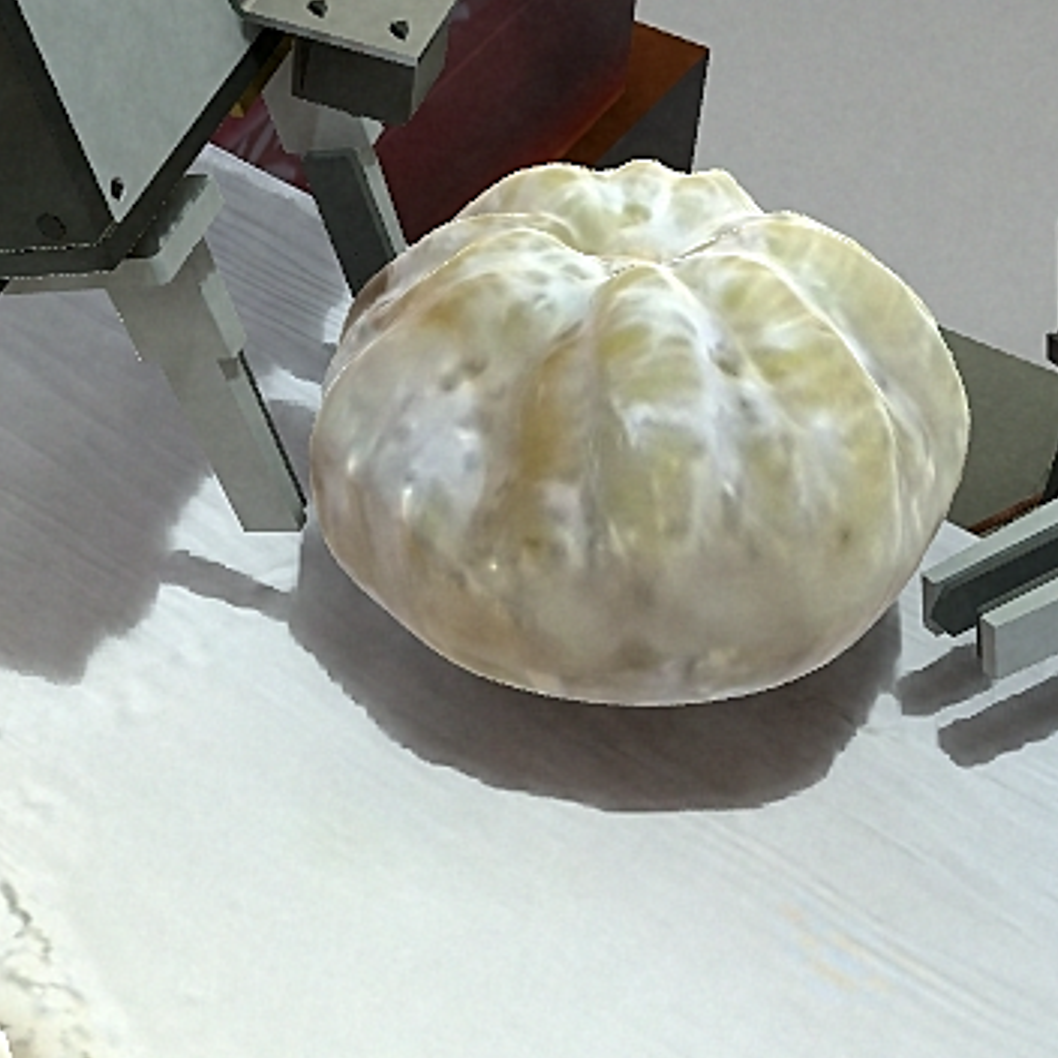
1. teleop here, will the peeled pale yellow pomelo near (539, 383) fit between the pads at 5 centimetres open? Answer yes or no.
no
